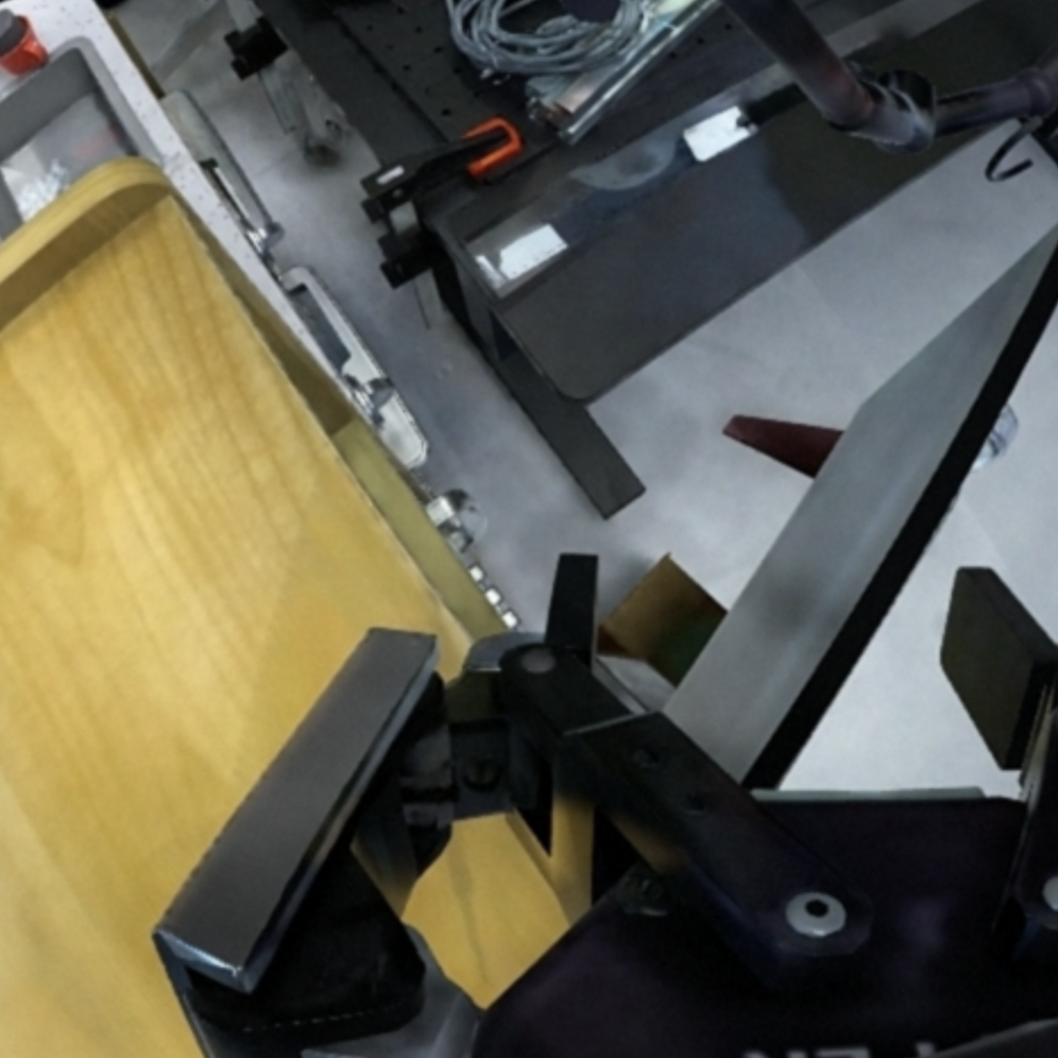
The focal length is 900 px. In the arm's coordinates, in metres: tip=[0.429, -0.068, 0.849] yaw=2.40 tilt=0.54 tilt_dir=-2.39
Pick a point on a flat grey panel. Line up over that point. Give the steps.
Flat grey panel: pixel (923, 465)
Where the gripper would land: (599, 644)
Offset right in the picture: about 0.064 m
Offset up in the picture: about 0.045 m
Picture right, in the arm's axes = (cos(yaw), sin(yaw)) = (cos(2.40), sin(2.40)) = (-0.737, 0.675)
Picture up, in the arm's axes = (-sin(yaw), cos(yaw)) = (-0.675, -0.737)
Move = offset right * picture right + offset up * picture up = 0.064 * (-0.737, 0.675) + 0.045 * (-0.675, -0.737) = (-0.078, 0.010) m
Goal = tip + move = (0.429, -0.068) + (-0.078, 0.010) = (0.351, -0.058) m
Length of the move = sqrt((-0.078)^2 + 0.010^2) = 0.079 m
Lined up already (within 0.02 m)? 0.079 >= 0.02, so no
